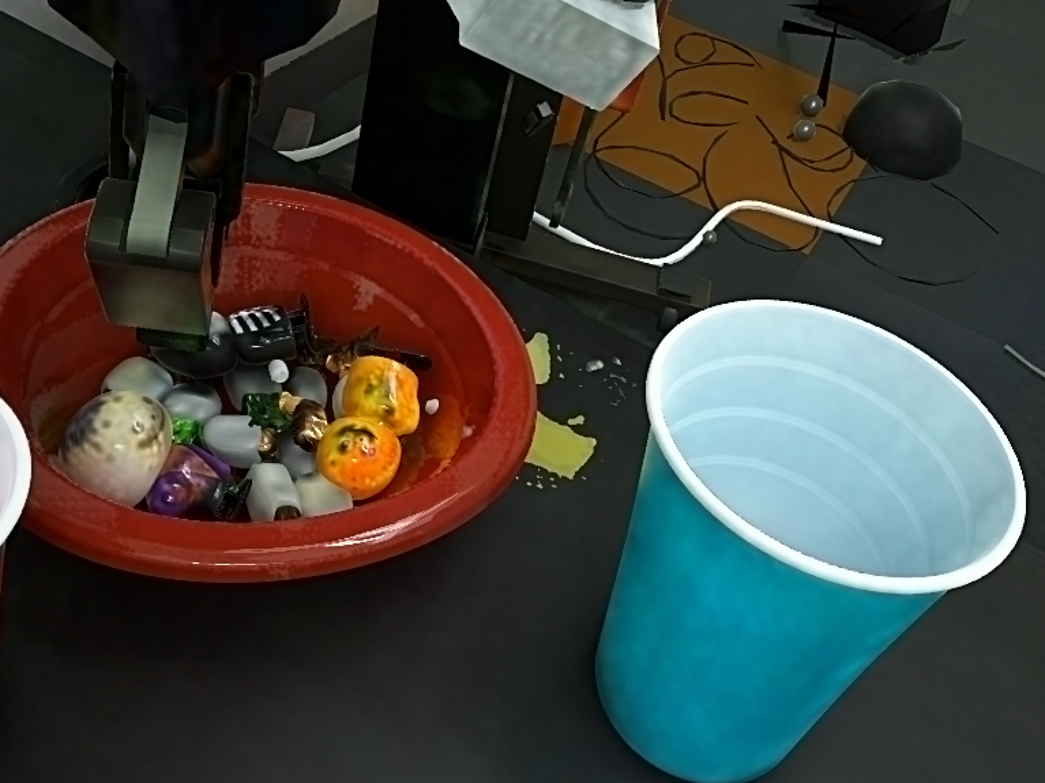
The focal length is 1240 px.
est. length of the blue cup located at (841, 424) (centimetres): 12.8
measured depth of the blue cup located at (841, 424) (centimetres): 35.3
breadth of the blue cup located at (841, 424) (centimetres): 8.5
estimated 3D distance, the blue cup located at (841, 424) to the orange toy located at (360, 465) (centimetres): 14.7
